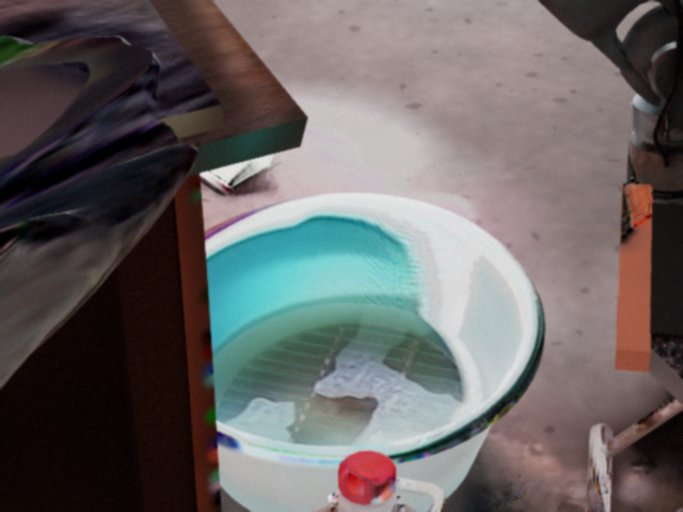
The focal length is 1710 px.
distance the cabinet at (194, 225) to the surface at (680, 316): 51.8 centimeters.
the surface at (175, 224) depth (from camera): 110.2 centimeters.
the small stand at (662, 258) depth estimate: 151.2 centimeters.
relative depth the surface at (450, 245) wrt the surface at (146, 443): 62.6 centimeters.
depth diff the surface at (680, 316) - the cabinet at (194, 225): 34.3 centimeters.
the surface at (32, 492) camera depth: 119.1 centimeters.
